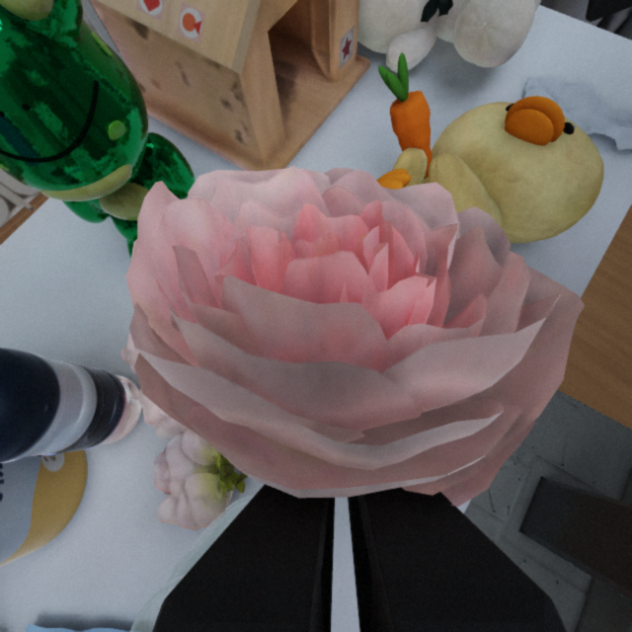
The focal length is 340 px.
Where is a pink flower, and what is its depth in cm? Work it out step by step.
Position in the image: (362, 364)
Edges: (131, 321), (569, 346)
Size in the image = √((569 − 131)² + (346 − 321)²) = 439 px
Real size ≈ 7.4 cm
Depth = focal length × real size ÷ size in the image = 340 × 7.4 ÷ 439 = 5.7 cm
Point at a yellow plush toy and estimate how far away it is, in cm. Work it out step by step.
Position in the image: (511, 181)
Edges: (392, 127), (599, 192)
Size in the image = √((599 − 392)² + (192 − 127)²) = 217 px
Real size ≈ 19.0 cm
Depth = focal length × real size ÷ size in the image = 340 × 19.0 ÷ 217 = 29.8 cm
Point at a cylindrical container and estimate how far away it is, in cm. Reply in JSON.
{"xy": [105, 397], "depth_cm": 29.4}
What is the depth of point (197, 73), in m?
0.342
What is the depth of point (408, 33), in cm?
41.6
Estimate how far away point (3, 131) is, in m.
0.199
